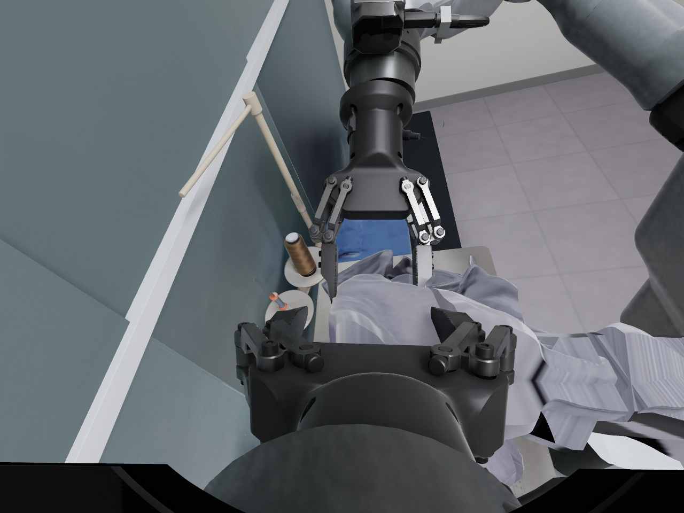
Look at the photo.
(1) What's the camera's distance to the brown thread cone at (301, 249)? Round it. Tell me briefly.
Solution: 81 cm.
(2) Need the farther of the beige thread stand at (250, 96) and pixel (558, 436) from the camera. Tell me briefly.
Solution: Farther: the beige thread stand at (250, 96)
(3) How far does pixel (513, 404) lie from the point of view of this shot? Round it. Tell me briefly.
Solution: 20 cm from the camera.
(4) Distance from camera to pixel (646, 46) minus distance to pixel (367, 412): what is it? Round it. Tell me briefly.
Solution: Close to 33 cm.
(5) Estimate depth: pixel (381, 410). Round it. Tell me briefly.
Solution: 8 cm from the camera.
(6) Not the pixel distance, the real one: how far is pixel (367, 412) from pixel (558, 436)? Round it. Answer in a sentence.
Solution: That's roughly 20 cm.
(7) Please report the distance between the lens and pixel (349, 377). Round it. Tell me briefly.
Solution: Around 10 cm.
